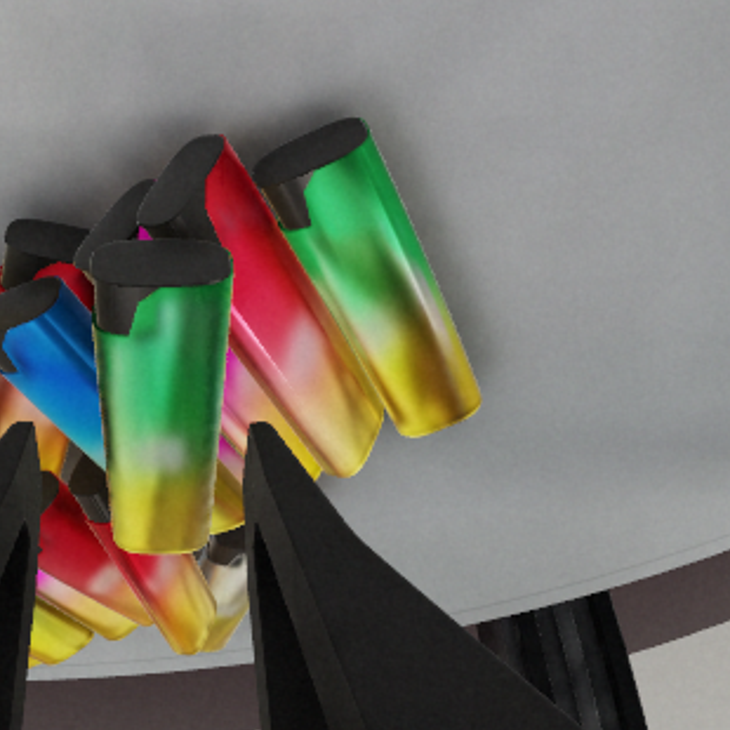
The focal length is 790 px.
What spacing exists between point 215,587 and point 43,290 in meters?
0.130

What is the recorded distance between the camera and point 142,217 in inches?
4.42

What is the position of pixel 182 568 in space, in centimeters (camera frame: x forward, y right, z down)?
(19.9, -4.6, 5.4)

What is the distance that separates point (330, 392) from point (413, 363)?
0.018 m

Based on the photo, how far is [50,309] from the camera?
118 millimetres

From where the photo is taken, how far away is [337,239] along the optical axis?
0.430ft

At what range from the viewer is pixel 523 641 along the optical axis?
610 millimetres

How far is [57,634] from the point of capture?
0.701 ft

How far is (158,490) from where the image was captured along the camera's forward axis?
0.469 feet

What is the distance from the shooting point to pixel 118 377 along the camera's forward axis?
0.386 ft

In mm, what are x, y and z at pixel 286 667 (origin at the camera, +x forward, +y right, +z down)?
(102, -9, 41)

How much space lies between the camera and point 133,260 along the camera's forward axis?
0.106 meters

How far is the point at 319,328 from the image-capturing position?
0.480ft

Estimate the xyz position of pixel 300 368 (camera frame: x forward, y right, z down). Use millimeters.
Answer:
(143, -12, 1)
